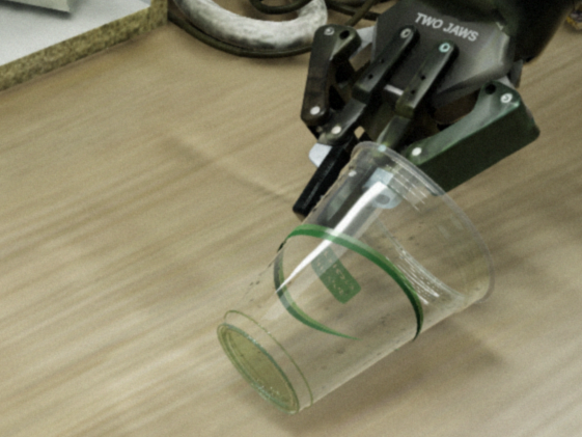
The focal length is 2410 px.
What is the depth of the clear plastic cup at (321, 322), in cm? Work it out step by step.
Real size: about 12.5 cm
Edges: (254, 390), (448, 196)
Size in pixels = sqrt((448 - 254)^2 + (390 - 196)^2) = 274 px
Distance = focal length * real size / size in pixels = 2410 * 12.5 / 274 = 109.9 cm
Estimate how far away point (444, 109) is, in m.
1.119
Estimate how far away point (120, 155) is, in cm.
126.9
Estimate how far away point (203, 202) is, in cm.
123.2
